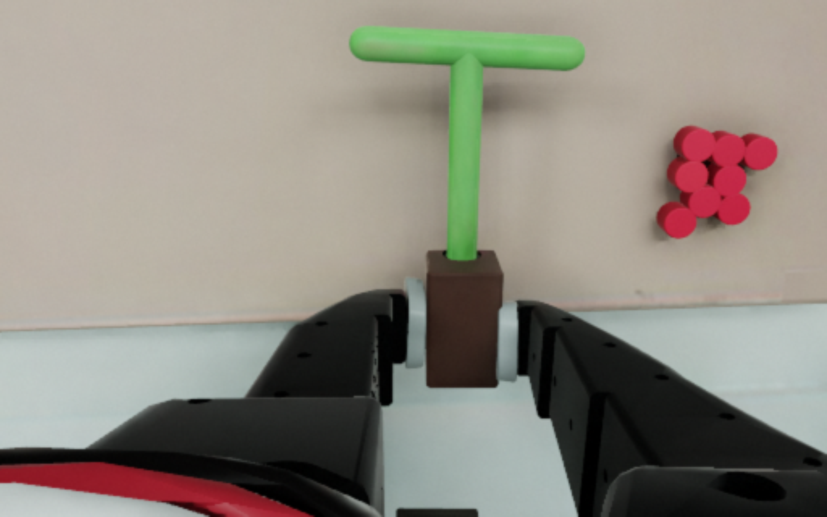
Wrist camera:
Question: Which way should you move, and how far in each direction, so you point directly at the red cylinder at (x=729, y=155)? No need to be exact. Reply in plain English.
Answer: 6 centimetres to the right and 2 centimetres up to line up with the red cylinder at (x=729, y=155).

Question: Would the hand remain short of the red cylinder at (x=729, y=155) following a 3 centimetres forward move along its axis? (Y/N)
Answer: N

